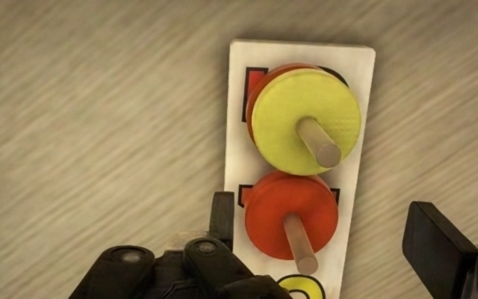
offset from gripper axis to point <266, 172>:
2 cm to the left, 1 cm up
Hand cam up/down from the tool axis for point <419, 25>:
up
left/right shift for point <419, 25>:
4 cm to the right
